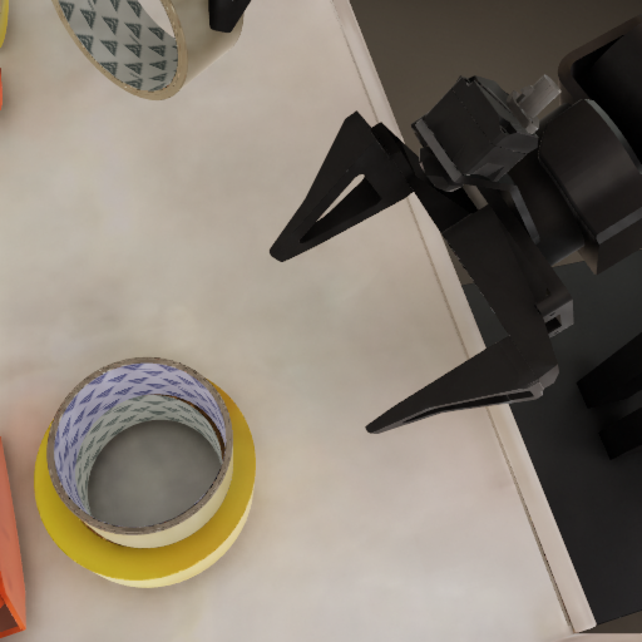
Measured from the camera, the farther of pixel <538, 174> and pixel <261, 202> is pixel <261, 202>.
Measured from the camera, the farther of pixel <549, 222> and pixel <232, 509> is pixel <232, 509>.
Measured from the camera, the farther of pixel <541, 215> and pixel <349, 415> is pixel <349, 415>.
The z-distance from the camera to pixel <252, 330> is 17.4 inches.
